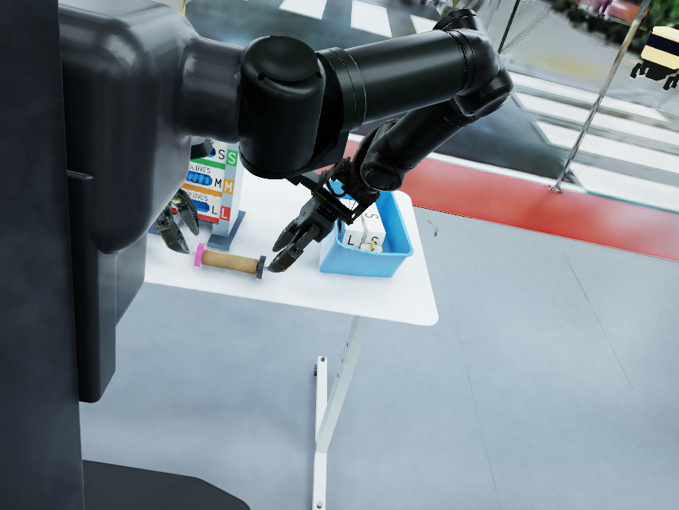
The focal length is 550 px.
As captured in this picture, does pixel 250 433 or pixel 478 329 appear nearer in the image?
pixel 250 433

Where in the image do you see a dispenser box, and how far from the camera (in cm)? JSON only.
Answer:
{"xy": [228, 229], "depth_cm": 122.7}

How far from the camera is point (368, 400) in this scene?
199.7 cm

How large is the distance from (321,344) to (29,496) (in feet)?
5.44

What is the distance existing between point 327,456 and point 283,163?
1.37 meters

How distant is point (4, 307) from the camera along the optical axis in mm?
421

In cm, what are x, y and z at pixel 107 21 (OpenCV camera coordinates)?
(-18.5, -18.7, 45.3)

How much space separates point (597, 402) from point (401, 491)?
1.02 metres

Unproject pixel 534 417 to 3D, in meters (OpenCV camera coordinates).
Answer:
(0.748, 0.624, 2.093)

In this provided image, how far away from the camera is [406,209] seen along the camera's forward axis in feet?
5.13

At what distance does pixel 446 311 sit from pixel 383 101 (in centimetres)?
201.9

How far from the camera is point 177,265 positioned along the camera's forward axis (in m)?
1.14

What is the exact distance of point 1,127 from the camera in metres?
0.37

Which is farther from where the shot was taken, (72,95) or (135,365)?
(135,365)

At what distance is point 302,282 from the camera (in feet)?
3.90

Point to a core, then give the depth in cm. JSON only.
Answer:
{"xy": [224, 261], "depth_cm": 113.7}

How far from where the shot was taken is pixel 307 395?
1.96m

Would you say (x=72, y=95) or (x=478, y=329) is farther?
(x=478, y=329)

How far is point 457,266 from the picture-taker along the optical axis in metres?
2.88
